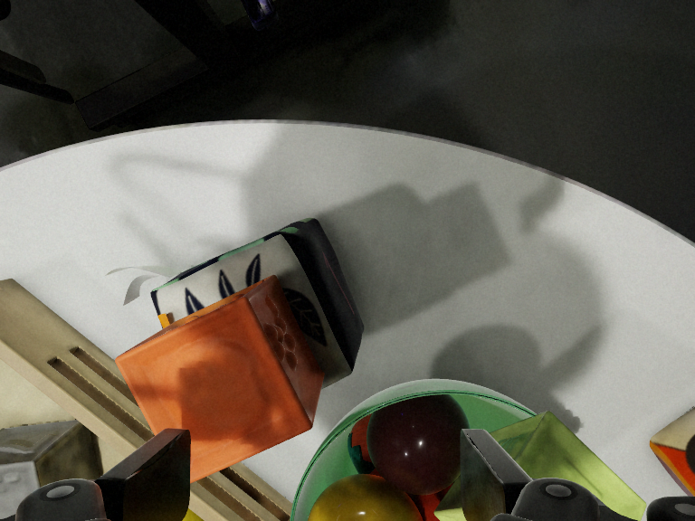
sideways and up-down end effector shift to the orange block at (251, 390): 2.9 cm left, then 1.0 cm up
side offset from the jaws to point (579, 426): 15.6 cm right
sideways move to point (452, 212): 7.1 cm right
gripper advance needed to reach the orange block at (251, 390): 3.6 cm
point (675, 237) offset from fingertips: 20.7 cm right, then 7.6 cm up, then 15.1 cm forward
